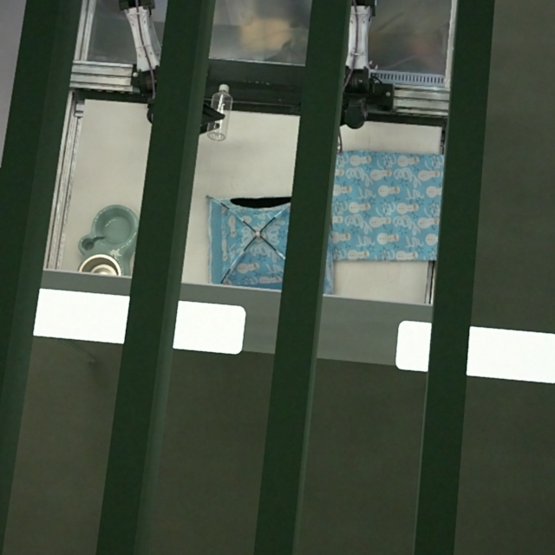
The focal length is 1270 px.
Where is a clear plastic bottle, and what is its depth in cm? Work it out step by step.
Position in the image: (218, 102)
Endpoints: (215, 140), (224, 90)
Size in pixels = √((224 - 215)² + (140 - 90)²) = 51 px
Actual size ≈ 15.1 cm
Depth = focal length × actual size / size in pixels = 1270 × 15.1 / 51 = 376.0 cm
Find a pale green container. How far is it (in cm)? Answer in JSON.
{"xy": [119, 219], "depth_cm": 389.0}
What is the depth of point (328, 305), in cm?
297.6
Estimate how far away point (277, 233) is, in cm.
360.1
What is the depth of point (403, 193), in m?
3.843
